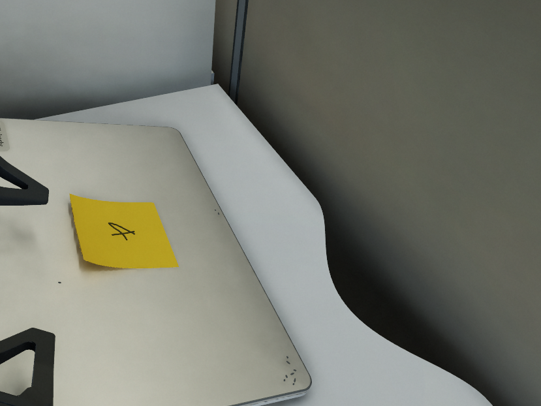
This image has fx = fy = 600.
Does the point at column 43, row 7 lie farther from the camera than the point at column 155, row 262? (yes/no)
yes
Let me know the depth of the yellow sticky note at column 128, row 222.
approx. 49.0 centimetres
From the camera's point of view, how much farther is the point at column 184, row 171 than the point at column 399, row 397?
approx. 13.1 centimetres
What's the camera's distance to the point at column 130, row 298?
approx. 43.0 centimetres
